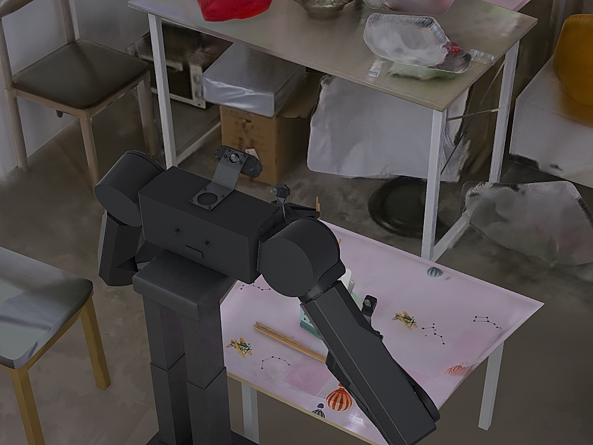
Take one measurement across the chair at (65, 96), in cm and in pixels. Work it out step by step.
True size: about 53.1 cm
Edges: (6, 104), (150, 86)
Size in the image = sqrt((150 - 6)^2 + (104 - 86)^2) = 145 px
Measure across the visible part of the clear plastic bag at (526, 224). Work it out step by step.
True size: about 25.7 cm
Edges: (526, 183), (526, 254)
Size in the image = 254 - 183 = 71 px
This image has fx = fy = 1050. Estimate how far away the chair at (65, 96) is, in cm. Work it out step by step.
Depth = focal length * true size / size in the image = 1050 * 53.1 / 145 = 384.5 cm
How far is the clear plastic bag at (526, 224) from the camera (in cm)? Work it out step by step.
Depth = focal length * true size / size in the image = 1050 * 25.7 / 71 = 380.1 cm
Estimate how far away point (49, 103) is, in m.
3.82
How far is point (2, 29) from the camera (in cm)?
372.3
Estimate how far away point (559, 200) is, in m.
3.66
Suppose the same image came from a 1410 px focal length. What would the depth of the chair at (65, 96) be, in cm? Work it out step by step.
Depth = focal length * true size / size in the image = 1410 * 53.1 / 145 = 516.4 cm
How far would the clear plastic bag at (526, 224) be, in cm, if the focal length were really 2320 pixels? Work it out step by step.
Depth = focal length * true size / size in the image = 2320 * 25.7 / 71 = 839.8 cm
